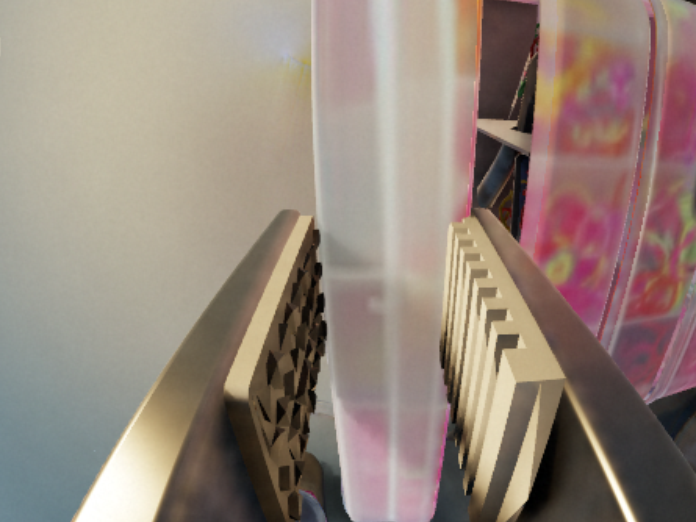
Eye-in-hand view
1. Find the distance between point column 662, row 288 and the camera. Measure in cm. Answer in JSON.
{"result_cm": 11.9}
2. is point column 610, row 105 behind point column 427, row 286 depth-wise
Answer in JSON.
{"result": true}
3. How far is point column 312, row 507 from me, looking through this camera? Measure in cm. Answer in JSON.
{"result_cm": 23.0}
4. Tell me the distance from the viewpoint to point column 532, row 255. Measure in cm. Answer in JSON.
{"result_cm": 11.0}
5. What's the camera's distance to point column 579, row 197? Measure in cm. Answer in JSON.
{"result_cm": 10.4}
6. Quick one: depth of point column 588, row 158? Measure in cm. Answer in JSON.
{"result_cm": 10.0}
